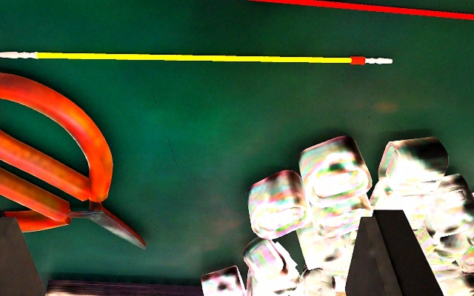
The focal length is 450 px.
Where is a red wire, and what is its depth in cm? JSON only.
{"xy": [447, 15], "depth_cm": 17.3}
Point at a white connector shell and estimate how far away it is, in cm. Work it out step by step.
Pixel: (321, 173)
Edge pixels: (302, 182), (364, 161)
Apparent size = √((364 − 302)² + (182 − 161)²) = 65 px
True size ≈ 2.9 cm
Distance from the camera = focal length × true size / apparent size = 450 × 2.9 / 65 = 20.1 cm
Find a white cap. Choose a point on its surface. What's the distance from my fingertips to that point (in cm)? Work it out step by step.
Where the fingertips would meet: at (192, 254), depth ≈ 11.0 cm
White cap: at (262, 253), depth ≈ 25.8 cm
Ahead = object depth − fingertip depth = 25.8 − 11.0 = 14.8 cm
Right of the fingertips ≈ 2.5 cm
Down from the fingertips ≈ 3.4 cm
Straight-line distance = √(ahead² + right² + down²) = √(14.8² + 2.5² + 3.4²) = 15.4 cm
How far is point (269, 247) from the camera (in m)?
0.272
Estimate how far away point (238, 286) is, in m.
0.270
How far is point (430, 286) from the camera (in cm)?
8.5
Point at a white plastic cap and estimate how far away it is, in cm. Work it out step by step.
Pixel: (277, 197)
Edge pixels: (268, 176), (287, 233)
Apparent size = √((287 − 268)² + (233 − 176)²) = 60 px
True size ≈ 3.0 cm
Distance from the camera = focal length × true size / apparent size = 450 × 3.0 / 60 = 22.5 cm
